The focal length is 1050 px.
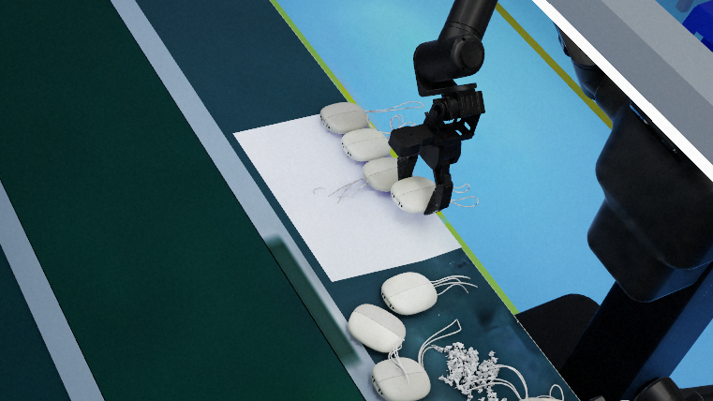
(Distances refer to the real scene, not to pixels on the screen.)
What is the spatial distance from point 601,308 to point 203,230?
33.08 inches

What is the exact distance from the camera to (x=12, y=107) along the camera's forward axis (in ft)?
6.804

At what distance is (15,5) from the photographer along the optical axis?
2.291 metres

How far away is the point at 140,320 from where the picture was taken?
1792 millimetres

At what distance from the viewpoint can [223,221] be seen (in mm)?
1992

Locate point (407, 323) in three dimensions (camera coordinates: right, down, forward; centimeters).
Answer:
(9.2, 22.5, 192.6)

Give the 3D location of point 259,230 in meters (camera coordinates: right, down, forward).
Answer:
(-0.185, 0.058, 1.995)

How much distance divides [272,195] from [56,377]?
0.578 m

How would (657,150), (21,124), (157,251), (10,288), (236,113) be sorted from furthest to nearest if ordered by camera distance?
(236,113) → (21,124) → (157,251) → (10,288) → (657,150)

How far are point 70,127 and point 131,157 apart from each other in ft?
0.456

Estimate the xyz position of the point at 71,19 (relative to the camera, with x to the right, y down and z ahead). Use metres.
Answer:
(-0.625, -0.398, 2.301)

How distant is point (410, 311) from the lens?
192.2 cm

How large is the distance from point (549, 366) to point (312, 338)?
44.3 centimetres

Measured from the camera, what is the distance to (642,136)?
1678mm

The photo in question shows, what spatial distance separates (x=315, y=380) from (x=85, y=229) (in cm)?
50.4

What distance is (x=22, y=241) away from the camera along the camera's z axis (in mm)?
1851

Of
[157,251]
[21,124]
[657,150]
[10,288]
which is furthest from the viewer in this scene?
[21,124]

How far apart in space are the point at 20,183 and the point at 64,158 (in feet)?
0.339

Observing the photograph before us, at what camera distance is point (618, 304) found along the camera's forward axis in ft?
7.014

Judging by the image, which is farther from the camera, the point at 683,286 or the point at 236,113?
the point at 236,113

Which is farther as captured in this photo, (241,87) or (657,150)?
(241,87)

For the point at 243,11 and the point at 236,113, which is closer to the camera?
the point at 236,113

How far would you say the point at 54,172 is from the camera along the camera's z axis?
1980mm
